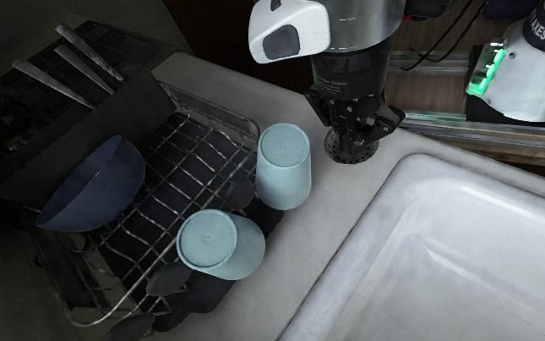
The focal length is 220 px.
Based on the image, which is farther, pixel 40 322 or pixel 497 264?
pixel 40 322

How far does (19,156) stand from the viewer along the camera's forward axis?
1.397 ft

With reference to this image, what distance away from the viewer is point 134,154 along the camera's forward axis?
374 mm

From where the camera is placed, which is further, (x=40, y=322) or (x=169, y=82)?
(x=169, y=82)

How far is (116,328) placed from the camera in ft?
0.698

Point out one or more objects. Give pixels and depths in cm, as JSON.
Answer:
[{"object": "blue bowl", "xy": [101, 206], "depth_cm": 32.6}, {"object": "dish rack cutlery holder", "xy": [126, 107], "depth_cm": 45.5}, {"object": "light blue cup", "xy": [287, 146], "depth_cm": 23.9}, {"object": "silver utensil", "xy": [69, 33], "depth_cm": 42.2}]

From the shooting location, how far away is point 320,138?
0.436m

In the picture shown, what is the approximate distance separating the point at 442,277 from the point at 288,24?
505 millimetres

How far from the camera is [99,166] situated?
44.7cm

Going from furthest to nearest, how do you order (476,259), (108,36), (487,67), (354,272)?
(108,36) > (487,67) > (476,259) > (354,272)

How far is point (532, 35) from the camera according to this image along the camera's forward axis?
300 millimetres

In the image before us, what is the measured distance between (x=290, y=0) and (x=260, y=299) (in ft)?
1.120

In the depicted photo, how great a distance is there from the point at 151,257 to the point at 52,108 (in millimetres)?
677

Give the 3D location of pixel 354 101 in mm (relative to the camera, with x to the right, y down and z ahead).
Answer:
(93, -77, 247)

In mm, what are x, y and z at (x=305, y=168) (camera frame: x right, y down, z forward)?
(39, -1, 249)

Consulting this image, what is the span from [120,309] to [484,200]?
519 mm

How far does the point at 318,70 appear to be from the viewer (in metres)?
0.217

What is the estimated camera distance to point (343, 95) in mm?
220
